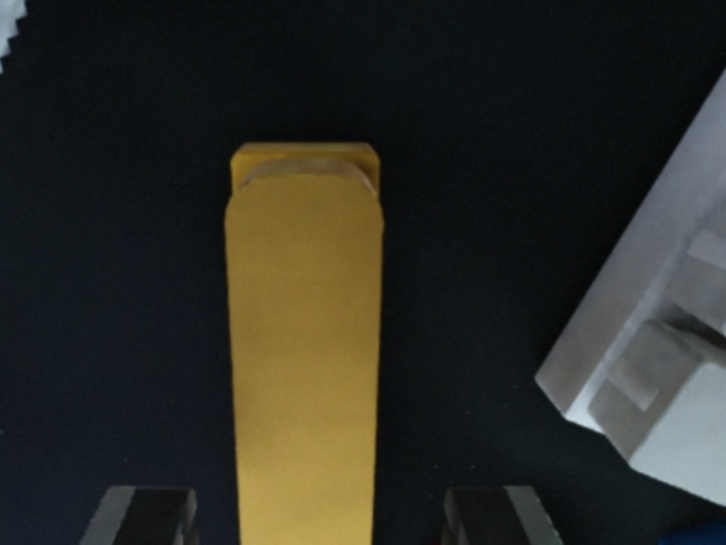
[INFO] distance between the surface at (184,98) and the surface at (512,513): 11 cm
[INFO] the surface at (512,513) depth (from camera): 10 cm
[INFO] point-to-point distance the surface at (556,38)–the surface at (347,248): 7 cm
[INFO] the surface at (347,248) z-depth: 11 cm
